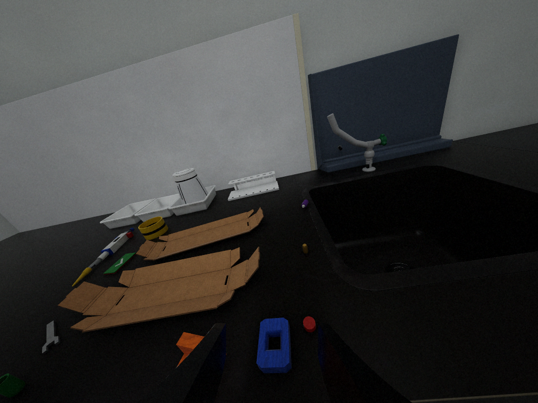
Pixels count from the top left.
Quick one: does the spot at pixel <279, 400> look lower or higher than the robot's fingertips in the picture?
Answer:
lower
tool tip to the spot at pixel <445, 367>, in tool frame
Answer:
right: 20.1 centimetres, down: 11.0 centimetres, forward: 9.1 centimetres
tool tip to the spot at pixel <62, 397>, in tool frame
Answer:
left: 30.7 centimetres, down: 21.1 centimetres, forward: 14.5 centimetres
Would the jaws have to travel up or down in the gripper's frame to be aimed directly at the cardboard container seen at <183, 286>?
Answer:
down
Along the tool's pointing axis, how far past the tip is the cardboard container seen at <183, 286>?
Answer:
28.2 centimetres
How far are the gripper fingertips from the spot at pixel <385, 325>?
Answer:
23.6 centimetres
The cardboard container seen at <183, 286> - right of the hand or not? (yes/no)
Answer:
no
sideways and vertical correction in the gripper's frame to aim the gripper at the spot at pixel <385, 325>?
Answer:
right: 16.4 centimetres, down: 9.7 centimetres
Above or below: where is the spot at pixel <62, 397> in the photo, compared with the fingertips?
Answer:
below
